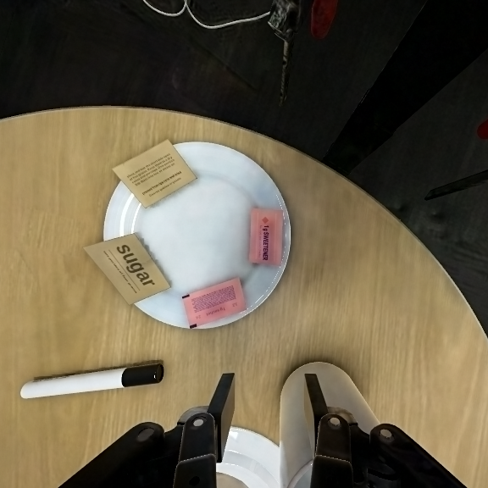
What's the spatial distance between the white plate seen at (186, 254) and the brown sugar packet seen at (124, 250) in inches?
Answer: I get 2.4 inches.
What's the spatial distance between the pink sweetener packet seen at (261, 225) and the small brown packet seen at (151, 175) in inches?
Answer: I get 4.7 inches.
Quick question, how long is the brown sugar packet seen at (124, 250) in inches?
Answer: It comes to about 2.8 inches.
